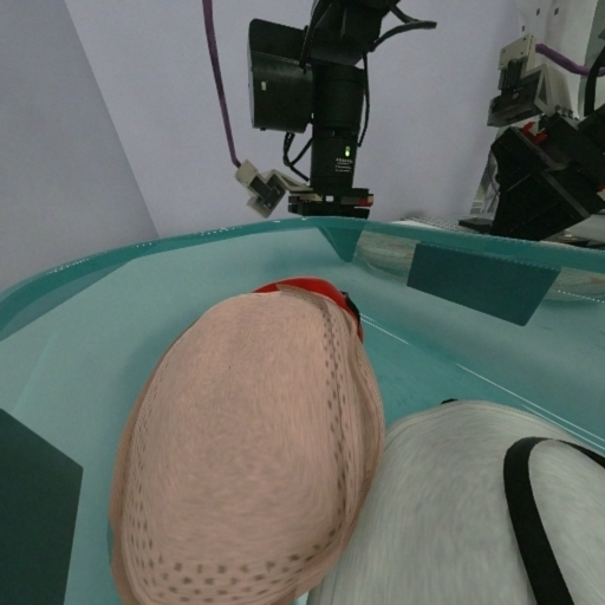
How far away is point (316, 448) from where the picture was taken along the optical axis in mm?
64

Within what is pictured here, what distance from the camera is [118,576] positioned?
0.202ft

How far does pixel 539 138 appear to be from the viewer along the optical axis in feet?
0.602

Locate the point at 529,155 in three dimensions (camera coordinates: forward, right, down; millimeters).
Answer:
(173, 192, -124)

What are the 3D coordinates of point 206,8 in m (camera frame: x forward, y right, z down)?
(0.129, -0.061, -0.185)

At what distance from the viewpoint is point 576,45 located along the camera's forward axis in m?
0.250

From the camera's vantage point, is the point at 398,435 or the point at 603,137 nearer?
the point at 398,435

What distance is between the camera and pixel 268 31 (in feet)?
0.599

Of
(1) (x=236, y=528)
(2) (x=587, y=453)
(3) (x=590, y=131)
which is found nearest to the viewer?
(1) (x=236, y=528)

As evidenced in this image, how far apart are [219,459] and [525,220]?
0.301 m

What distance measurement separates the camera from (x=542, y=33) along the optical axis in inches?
9.79

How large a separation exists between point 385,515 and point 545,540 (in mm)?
37

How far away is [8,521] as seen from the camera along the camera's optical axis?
1.76 inches

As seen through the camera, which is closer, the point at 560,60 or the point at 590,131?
the point at 590,131

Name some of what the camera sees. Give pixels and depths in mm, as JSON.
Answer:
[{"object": "beige pink bra", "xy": [283, 488], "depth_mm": 59}]

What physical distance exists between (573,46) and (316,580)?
53.9 centimetres

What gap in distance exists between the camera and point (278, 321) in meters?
0.091

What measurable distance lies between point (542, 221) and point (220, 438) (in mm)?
306
